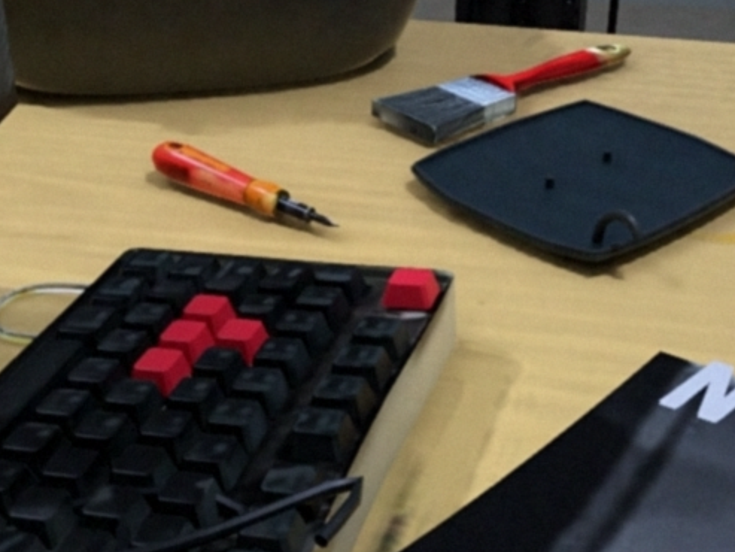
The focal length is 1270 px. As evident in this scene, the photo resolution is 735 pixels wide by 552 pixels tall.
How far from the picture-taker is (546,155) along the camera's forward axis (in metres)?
0.64

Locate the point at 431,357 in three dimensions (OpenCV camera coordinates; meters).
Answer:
(0.023, 0.029, 0.457)

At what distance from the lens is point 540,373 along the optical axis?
47.8 centimetres

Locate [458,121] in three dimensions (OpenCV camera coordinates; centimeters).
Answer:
(4.8, -8.1, 66.5)

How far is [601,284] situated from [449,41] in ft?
1.03

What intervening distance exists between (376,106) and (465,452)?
29.0 centimetres

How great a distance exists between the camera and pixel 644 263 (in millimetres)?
552

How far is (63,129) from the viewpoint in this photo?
2.237ft

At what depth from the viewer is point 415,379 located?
43.9cm

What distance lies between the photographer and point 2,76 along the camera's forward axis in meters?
0.46

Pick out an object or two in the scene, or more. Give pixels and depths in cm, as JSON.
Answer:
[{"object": "black cable", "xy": [331, 525], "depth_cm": 34.0}, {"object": "orange bit screwdriver", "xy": [222, 179], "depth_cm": 59.6}, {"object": "black square plate", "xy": [623, 200], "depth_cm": 59.8}, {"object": "red paint brush", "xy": [468, 105], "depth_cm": 67.9}]

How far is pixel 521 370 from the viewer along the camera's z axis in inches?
18.87

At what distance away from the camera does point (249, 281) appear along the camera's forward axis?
47.6cm
